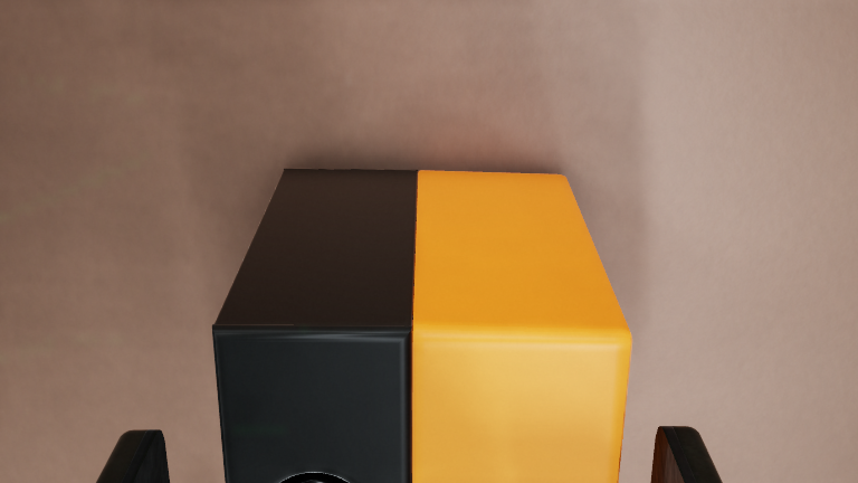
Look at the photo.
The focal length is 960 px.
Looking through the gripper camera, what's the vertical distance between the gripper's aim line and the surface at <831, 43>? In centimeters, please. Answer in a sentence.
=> The up/down offset of the surface at <831, 43> from the tool axis, in the tool frame, is 6.4cm up.
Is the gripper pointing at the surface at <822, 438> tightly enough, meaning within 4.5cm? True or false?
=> False
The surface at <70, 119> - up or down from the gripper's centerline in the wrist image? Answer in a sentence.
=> For the fingers to point right at the surface at <70, 119>, the wrist-cam view says move up.
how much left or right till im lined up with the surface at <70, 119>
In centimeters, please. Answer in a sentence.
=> Laterally, the surface at <70, 119> lies away from the gripper tips by 7.5cm left.
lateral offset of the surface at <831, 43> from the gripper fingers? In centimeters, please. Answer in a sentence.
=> Measured sideways from the fingers, the position of the surface at <831, 43> is 8.9cm right.
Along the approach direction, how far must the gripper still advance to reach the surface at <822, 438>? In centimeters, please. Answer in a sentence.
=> Along the gripper's pointing direction, the surface at <822, 438> lies ahead of the fingertips by 5.0cm.
